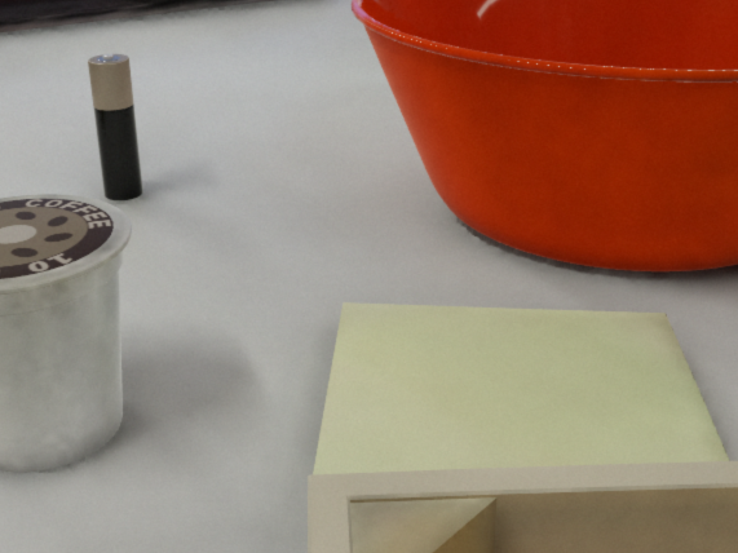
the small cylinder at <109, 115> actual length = 50 mm
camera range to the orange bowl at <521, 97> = 245 mm
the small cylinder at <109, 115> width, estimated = 14 mm
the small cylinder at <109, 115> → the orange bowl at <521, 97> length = 146 mm
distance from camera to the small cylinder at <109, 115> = 329 mm
